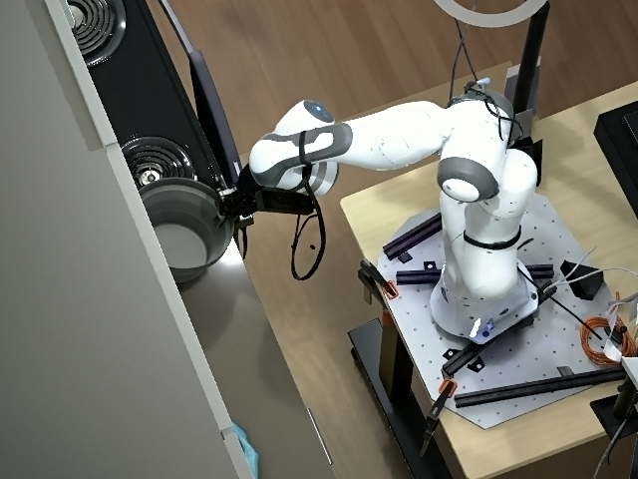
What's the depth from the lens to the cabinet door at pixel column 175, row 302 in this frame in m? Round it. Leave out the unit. 3.1
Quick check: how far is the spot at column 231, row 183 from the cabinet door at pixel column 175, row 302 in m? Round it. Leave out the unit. 1.7
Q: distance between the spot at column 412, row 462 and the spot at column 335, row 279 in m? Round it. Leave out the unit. 0.5
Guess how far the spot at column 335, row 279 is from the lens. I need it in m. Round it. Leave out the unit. 5.6
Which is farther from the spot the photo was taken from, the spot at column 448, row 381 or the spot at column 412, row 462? spot at column 412, row 462
